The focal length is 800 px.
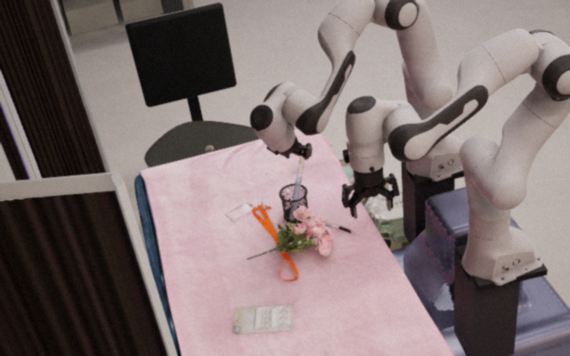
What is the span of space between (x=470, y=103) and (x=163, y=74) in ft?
6.288

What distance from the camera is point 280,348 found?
2.153 m

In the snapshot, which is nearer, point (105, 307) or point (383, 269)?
point (105, 307)

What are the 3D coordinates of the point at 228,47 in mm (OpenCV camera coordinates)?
(-247, -571, 3484)

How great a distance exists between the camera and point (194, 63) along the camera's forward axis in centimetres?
348.3

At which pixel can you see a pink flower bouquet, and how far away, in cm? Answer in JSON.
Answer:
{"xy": [295, 240], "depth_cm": 246.2}

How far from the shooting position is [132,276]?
1240 millimetres

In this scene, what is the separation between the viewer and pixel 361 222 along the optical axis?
2518mm

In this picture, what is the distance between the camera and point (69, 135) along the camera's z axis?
2652 mm

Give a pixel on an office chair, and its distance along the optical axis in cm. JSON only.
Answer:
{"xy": [187, 43], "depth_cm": 341.9}

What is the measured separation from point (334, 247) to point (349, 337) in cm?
36.2

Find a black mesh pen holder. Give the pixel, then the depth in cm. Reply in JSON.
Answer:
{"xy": [289, 200], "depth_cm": 249.6}

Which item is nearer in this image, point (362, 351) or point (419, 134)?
point (419, 134)

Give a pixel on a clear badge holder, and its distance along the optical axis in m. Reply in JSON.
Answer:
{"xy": [236, 212], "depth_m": 2.632}

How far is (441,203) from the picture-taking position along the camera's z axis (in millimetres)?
2501

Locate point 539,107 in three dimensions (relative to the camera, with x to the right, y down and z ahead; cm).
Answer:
(62.7, -17.5, 196.3)

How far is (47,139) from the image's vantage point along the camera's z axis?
8.139 feet

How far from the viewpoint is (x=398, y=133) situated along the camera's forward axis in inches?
72.23

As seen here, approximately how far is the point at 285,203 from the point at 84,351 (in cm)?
130.2

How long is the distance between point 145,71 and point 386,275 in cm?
161.7

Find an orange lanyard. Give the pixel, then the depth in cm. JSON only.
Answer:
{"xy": [265, 224], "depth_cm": 256.2}

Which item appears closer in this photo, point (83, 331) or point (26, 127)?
point (83, 331)
